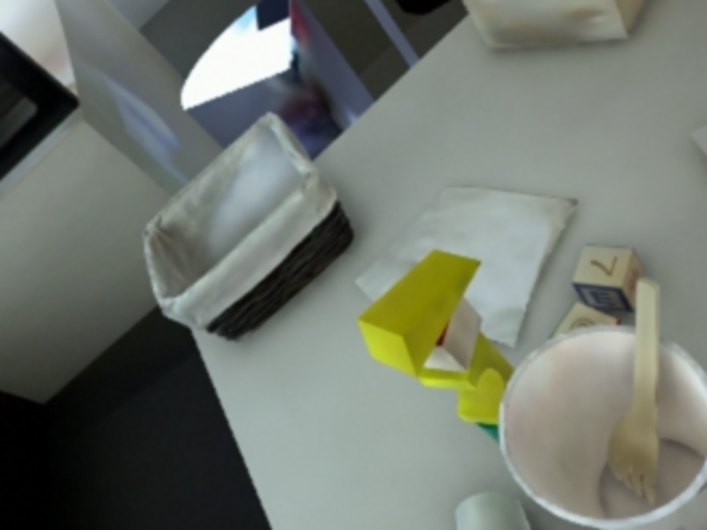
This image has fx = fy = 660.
Input: Which one is deeper in the image, the dark basket at (201, 283) or the surface at (147, 421)? Answer in a sentence.
Output: For the surface at (147, 421) versus the dark basket at (201, 283), the deeper object is the surface at (147, 421).
Input: Please give distance of the dark basket at (201, 283) from the surface at (445, 524). Use millimetres. Answer in a sentence.
Output: The straight-line distance between the dark basket at (201, 283) and the surface at (445, 524) is 265 mm.
Input: Which of the surface at (445, 524) and the surface at (419, 166) is at the front, depth-wise? Answer in a sentence.
Output: Between the surface at (445, 524) and the surface at (419, 166), the lens is nearest to the surface at (445, 524).
Input: How far from the camera would you say the surface at (102, 444) is (millimetres)? Answer in a sentence.
Output: From the viewpoint of this photo, the surface at (102, 444) is 1048 mm away.
Input: Which lies at a shorter distance from the camera: the surface at (195, 72) or the surface at (365, 229)? Answer in a sentence.
Output: In this photo, of the surface at (195, 72) and the surface at (365, 229), the one closer to the camera is the surface at (365, 229).
Input: Give me the range from the camera to the surface at (680, 388). Use millimetres. Answer in a sentence.
Output: The camera is separated from the surface at (680, 388) by 318 mm.
Input: How far does the surface at (365, 229) sit from the surface at (147, 421) (millimetres)? Answer in a sentence.
Output: The segment joining the surface at (147, 421) and the surface at (365, 229) has a length of 600 mm.
